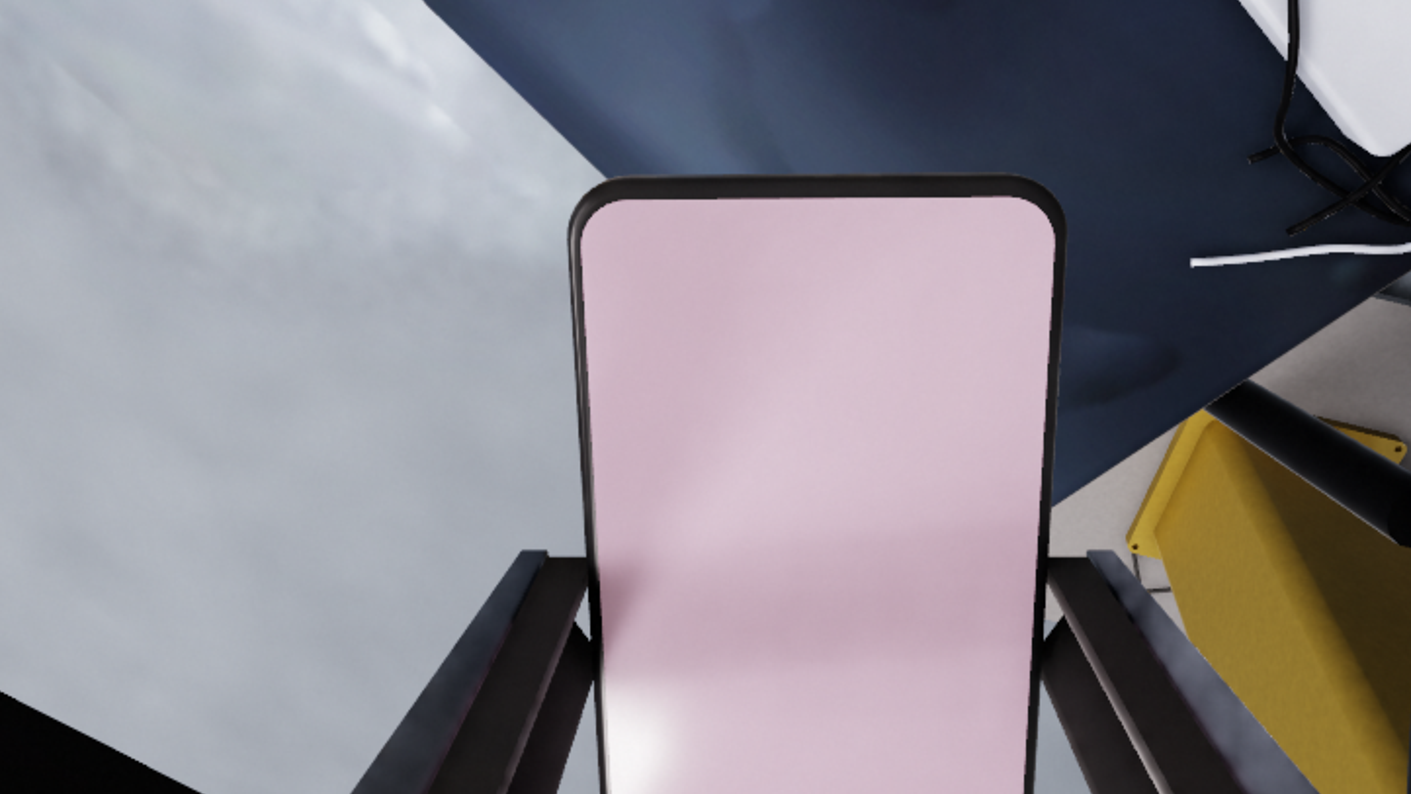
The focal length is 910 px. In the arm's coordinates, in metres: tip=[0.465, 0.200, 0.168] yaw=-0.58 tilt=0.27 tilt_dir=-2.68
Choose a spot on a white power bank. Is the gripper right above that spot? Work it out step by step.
White power bank: pixel (1370, 55)
Spot straight below the gripper: (881, 150)
Gap right in the picture ≈ 0.171 m
Gap up in the picture ≈ 0.051 m
Picture right, in the arm's axes = (cos(yaw), sin(yaw)) = (cos(-0.58), sin(-0.58)) = (0.836, -0.548)
Picture up, in the arm's axes = (-sin(yaw), cos(yaw)) = (0.548, 0.836)
Move = gap right × picture right + gap up × picture up = 0.171 × (0.836, -0.548) + 0.051 × (0.548, 0.836) = (0.171, -0.051) m
Goal = tip + move = (0.465, 0.200) + (0.171, -0.051) = (0.636, 0.149) m
Distance to move = √(0.171² + (-0.051)²) = 0.178 m
Lined up (within 0.02 m)? 0.178 ≥ 0.02, so no
